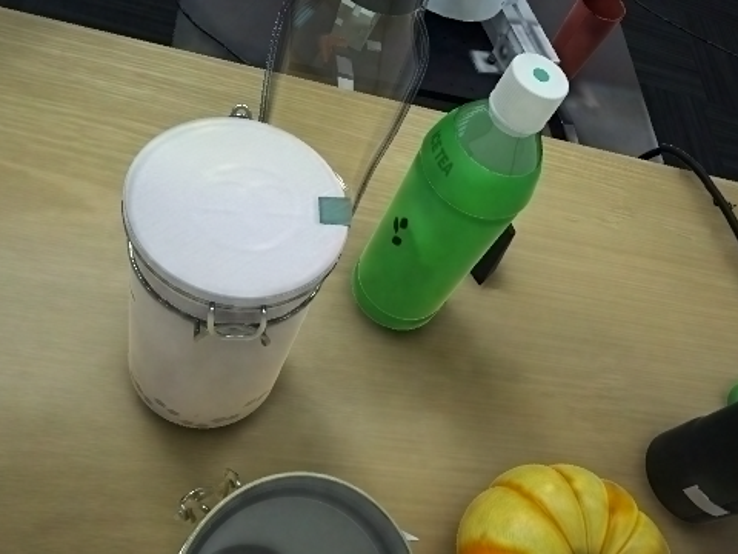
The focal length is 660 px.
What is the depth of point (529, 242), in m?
0.540
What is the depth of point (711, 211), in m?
0.634
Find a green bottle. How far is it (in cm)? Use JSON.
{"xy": [458, 162], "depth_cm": 32.7}
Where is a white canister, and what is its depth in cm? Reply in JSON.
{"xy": [232, 290], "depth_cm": 24.8}
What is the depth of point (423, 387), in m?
0.443
